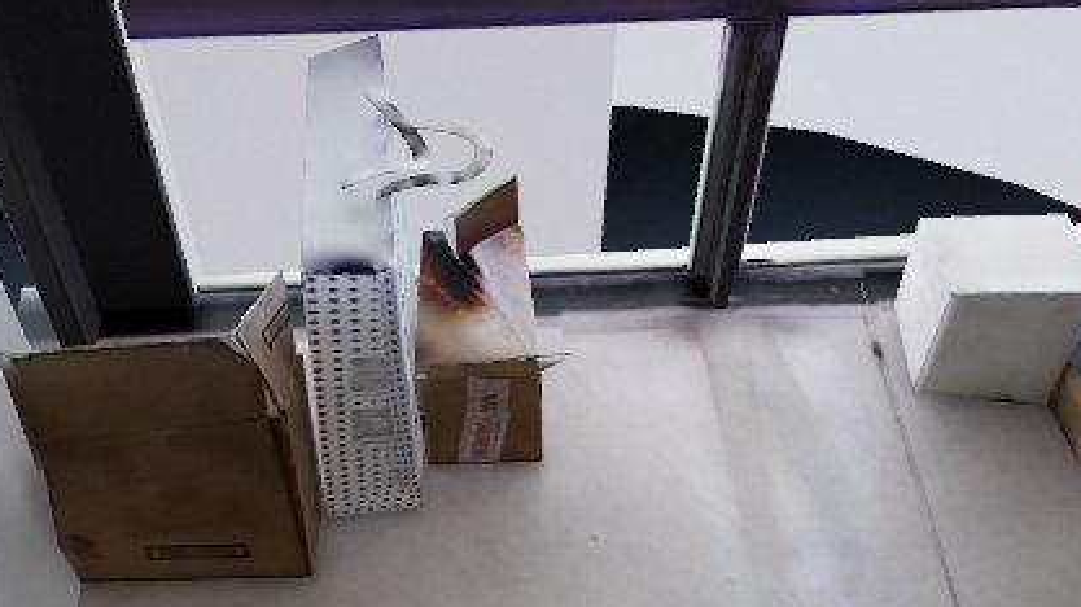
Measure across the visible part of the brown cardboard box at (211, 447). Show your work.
Actual span ≈ 25.7 cm
Endpoints: (49, 496), (313, 418)
Span in the image = √((313 - 49)² + (496 - 418)²) = 275 px
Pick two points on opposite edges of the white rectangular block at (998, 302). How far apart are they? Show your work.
Actual span ≈ 22.0 cm
Endpoints: (998, 215), (998, 401)
Span in the image = 401 - 215 = 186 px
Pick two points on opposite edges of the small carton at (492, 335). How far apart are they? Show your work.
Actual span ≈ 31.2 cm
Endpoints: (492, 187), (492, 463)
Span in the image = 463 - 187 = 276 px
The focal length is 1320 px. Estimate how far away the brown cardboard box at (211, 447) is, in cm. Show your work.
Depth = focal length · actual span / span in the image = 1320 · 25.7 / 275 = 123.4 cm
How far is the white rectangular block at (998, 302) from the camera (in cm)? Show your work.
Depth = focal length · actual span / span in the image = 1320 · 22.0 / 186 = 156.1 cm
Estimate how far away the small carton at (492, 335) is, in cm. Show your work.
Depth = focal length · actual span / span in the image = 1320 · 31.2 / 276 = 149.2 cm
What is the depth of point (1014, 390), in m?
1.546
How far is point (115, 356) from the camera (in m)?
1.105
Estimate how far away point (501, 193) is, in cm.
149.7
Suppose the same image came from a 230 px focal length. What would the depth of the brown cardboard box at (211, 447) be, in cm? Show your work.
Depth = focal length · actual span / span in the image = 230 · 25.7 / 275 = 21.5 cm
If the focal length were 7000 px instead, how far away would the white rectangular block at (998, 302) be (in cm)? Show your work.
Depth = focal length · actual span / span in the image = 7000 · 22.0 / 186 = 828.0 cm
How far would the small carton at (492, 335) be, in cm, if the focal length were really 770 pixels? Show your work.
Depth = focal length · actual span / span in the image = 770 · 31.2 / 276 = 87.0 cm
